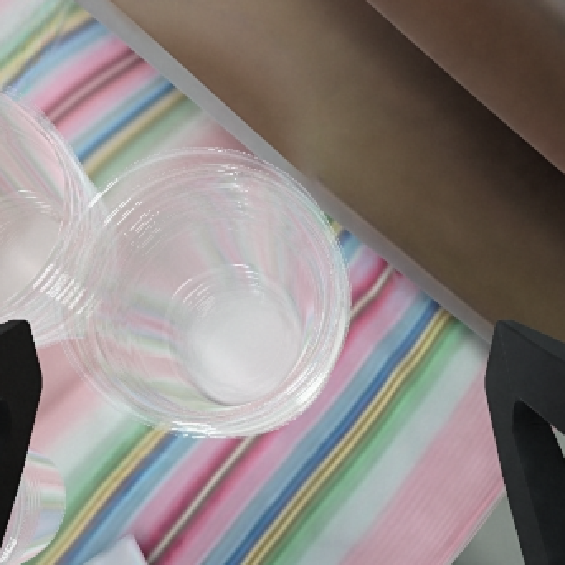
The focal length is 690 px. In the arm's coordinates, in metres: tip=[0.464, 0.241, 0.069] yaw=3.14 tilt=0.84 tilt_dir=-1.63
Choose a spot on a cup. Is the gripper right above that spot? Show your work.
Cup: at (275, 270)
Where the gripper would land: (252, 402)
Gap right in the image ~ 0.008 m
Gap up in the image ~ 0.046 m
Image right, in the arm's axes = (cos(yaw), sin(yaw)) = (cos(3.14), sin(3.14)) = (-1.000, 0.002)
Image up, in the arm's axes = (-sin(yaw), cos(yaw)) = (-0.002, -1.000)
Move = gap right * image right + gap up * image up = 0.008 * (-1.000, 0.002) + 0.046 * (-0.002, -1.000) = (-0.008, -0.046) m
New position = tip + move = (0.464, 0.241) + (-0.008, -0.046) = (0.456, 0.195) m
Distance to move = sqrt((-0.008)**2 + (-0.046)**2) = 0.047 m
Lined up (within 0.02 m)? 0.047 >= 0.02, so no
